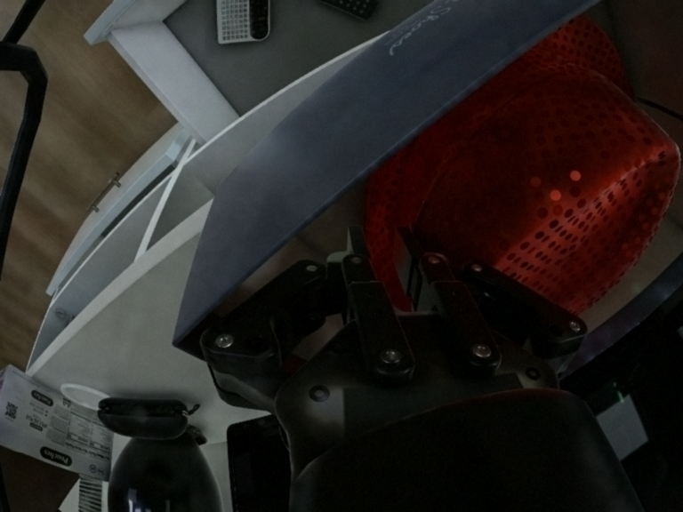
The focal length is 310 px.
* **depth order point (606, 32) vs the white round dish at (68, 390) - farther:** the white round dish at (68, 390)
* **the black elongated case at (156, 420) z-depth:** 33.8 cm
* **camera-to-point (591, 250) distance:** 13.4 cm
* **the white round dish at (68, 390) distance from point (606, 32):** 80.4 cm
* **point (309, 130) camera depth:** 10.0 cm
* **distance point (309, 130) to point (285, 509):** 41.4 cm
